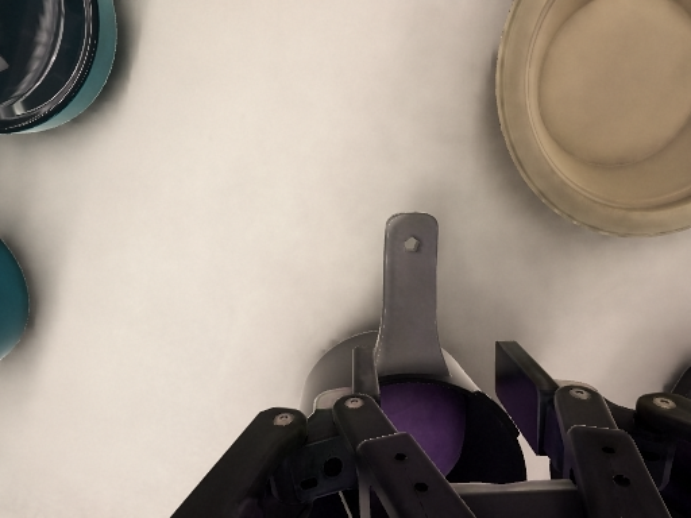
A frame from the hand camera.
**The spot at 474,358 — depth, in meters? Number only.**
0.281

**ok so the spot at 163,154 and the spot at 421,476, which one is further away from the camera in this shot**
spot at 163,154

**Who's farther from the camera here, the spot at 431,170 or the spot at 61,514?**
spot at 61,514

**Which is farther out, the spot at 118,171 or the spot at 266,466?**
spot at 118,171

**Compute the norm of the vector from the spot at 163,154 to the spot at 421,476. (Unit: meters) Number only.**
0.223

